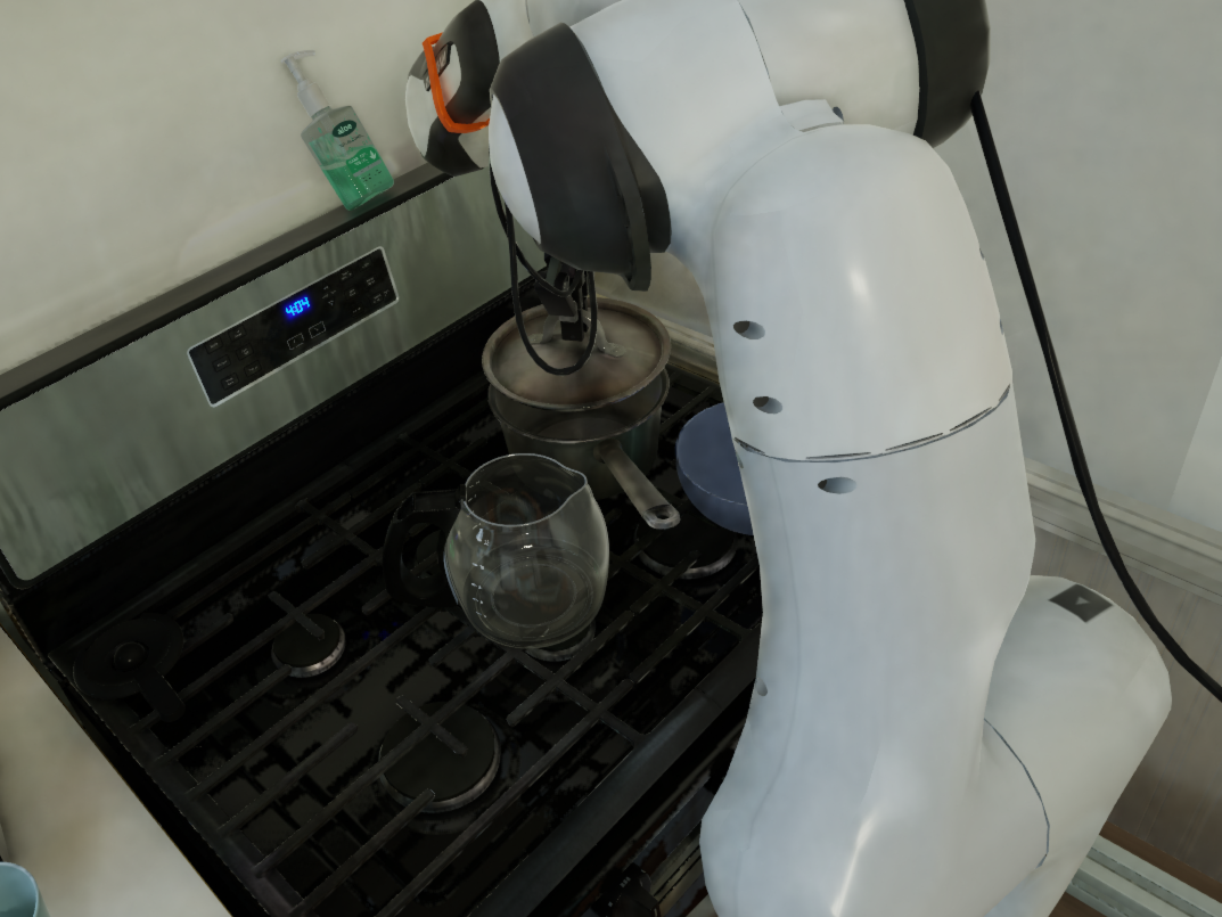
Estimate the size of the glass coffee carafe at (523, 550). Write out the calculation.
Actual size: about 19.6 cm
Edge pixels: (405, 499), (605, 585)
Size in the image = sqrt((605 - 405)^2 + (585 - 499)^2) = 218 px
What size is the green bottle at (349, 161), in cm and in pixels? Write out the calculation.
Actual size: about 10.9 cm
Edge pixels: (319, 110), (371, 198)
Size in the image = sqrt((371 - 319)^2 + (198 - 110)^2) = 102 px
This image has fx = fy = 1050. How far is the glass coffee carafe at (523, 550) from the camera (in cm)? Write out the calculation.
Depth = focal length * actual size / size in the image = 1050 * 19.6 / 218 = 94.4 cm
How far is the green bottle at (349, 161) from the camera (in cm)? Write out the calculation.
Depth = focal length * actual size / size in the image = 1050 * 10.9 / 102 = 112.2 cm
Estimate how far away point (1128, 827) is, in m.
1.237
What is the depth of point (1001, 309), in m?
1.028
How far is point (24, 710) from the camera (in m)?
1.030
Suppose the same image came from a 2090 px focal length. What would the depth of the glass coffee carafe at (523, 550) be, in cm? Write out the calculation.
Depth = focal length * actual size / size in the image = 2090 * 19.6 / 218 = 187.9 cm
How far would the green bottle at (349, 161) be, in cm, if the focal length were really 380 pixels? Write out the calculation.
Depth = focal length * actual size / size in the image = 380 * 10.9 / 102 = 40.6 cm
